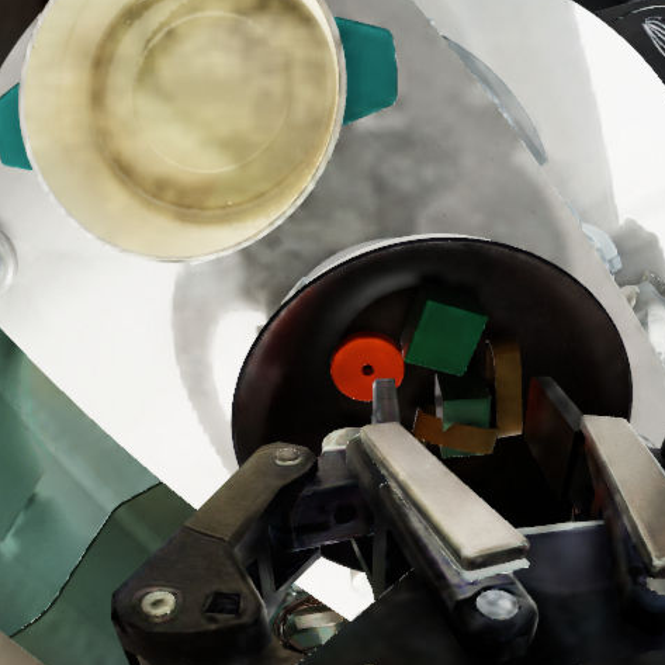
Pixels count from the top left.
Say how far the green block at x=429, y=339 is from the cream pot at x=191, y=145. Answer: 13.9 centimeters
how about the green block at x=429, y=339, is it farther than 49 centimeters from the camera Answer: nope
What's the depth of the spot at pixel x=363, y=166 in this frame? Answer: 26.9 centimeters
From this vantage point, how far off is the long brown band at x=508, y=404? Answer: 26.2 centimeters
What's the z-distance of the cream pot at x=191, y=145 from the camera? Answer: 23.9 centimeters
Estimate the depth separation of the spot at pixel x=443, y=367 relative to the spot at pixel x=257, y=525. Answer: 15.7 centimeters
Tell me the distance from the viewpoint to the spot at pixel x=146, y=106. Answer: 23.2 centimeters
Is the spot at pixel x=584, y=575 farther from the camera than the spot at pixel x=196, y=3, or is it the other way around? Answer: the spot at pixel x=196, y=3
